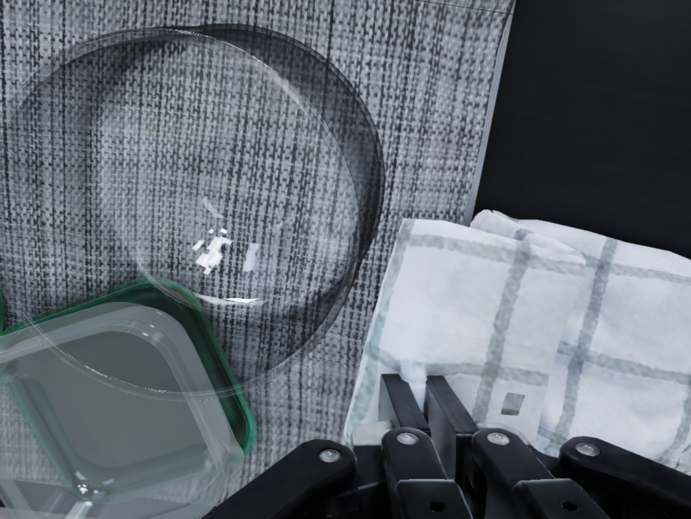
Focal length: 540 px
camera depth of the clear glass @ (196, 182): 198mm
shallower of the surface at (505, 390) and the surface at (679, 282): The surface at (505, 390)
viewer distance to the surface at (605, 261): 206mm
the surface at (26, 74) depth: 196mm
